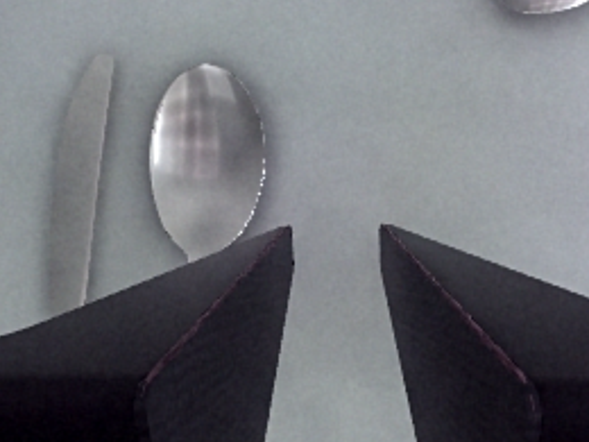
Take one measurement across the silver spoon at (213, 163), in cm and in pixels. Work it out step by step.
Real span ≈ 4.4 cm
Endpoints: (150, 163), (264, 163)
Apparent span = 264 − 150 = 114 px
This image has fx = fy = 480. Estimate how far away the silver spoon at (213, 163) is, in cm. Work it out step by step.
Depth = focal length × real span / apparent span = 480 × 4.4 / 114 = 18.5 cm
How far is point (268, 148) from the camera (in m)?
0.19
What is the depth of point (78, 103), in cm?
19.4
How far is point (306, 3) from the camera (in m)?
0.20
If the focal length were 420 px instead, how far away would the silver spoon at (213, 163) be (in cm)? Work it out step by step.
Depth = focal length × real span / apparent span = 420 × 4.4 / 114 = 16.2 cm
